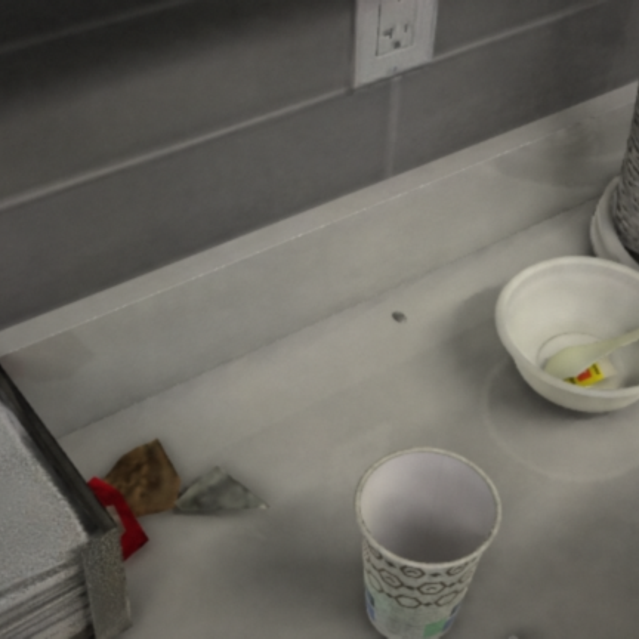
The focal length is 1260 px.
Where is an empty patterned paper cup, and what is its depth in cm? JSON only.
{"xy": [416, 552], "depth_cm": 86.0}
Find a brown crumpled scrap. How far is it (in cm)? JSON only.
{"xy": [150, 469], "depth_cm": 88.9}
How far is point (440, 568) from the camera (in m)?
0.739
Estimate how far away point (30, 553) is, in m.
0.727
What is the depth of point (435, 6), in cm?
90.4
